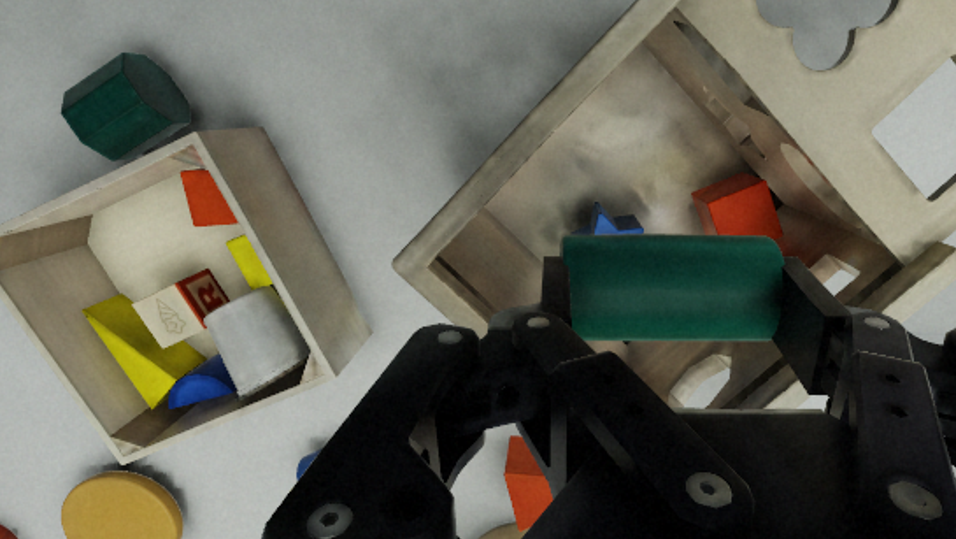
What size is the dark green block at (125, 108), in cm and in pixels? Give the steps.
True size ≈ 5.4 cm
Opposite edges: (79, 140), (171, 77)
Size in pixels = sqrt((171 - 79)^2 + (140 - 77)^2) = 112 px
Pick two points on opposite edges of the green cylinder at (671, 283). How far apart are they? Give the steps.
True size ≈ 3.0 cm
Opposite edges: (671, 233), (671, 340)
Size in pixels = 340 - 233 = 107 px
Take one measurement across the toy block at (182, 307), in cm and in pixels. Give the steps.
True size ≈ 2.9 cm
Opposite edges: (171, 284), (196, 333)
Size in pixels = sqrt((196 - 171)^2 + (333 - 284)^2) = 55 px
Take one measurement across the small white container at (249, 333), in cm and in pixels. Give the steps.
True size ≈ 4.6 cm
Opposite edges: (231, 301), (276, 380)
Size in pixels = sqrt((276 - 231)^2 + (380 - 301)^2) = 91 px
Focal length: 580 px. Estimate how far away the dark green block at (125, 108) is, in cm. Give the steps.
Depth = focal length * true size / size in pixels = 580 * 5.4 / 112 = 28.0 cm
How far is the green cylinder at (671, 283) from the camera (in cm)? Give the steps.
Depth = focal length * true size / size in pixels = 580 * 3.0 / 107 = 16.3 cm
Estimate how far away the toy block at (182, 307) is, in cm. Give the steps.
Depth = focal length * true size / size in pixels = 580 * 2.9 / 55 = 30.6 cm
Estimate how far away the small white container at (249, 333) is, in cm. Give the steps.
Depth = focal length * true size / size in pixels = 580 * 4.6 / 91 = 29.3 cm
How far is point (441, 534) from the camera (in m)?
0.076
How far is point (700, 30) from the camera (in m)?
0.184
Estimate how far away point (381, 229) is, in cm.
33.6
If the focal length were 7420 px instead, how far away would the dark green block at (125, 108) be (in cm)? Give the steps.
Depth = focal length * true size / size in pixels = 7420 * 5.4 / 112 = 357.8 cm
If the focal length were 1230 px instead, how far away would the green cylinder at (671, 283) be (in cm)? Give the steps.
Depth = focal length * true size / size in pixels = 1230 * 3.0 / 107 = 34.5 cm
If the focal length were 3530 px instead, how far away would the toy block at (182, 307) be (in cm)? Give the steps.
Depth = focal length * true size / size in pixels = 3530 * 2.9 / 55 = 186.1 cm
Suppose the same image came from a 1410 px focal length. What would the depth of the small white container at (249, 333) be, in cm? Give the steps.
Depth = focal length * true size / size in pixels = 1410 * 4.6 / 91 = 71.3 cm
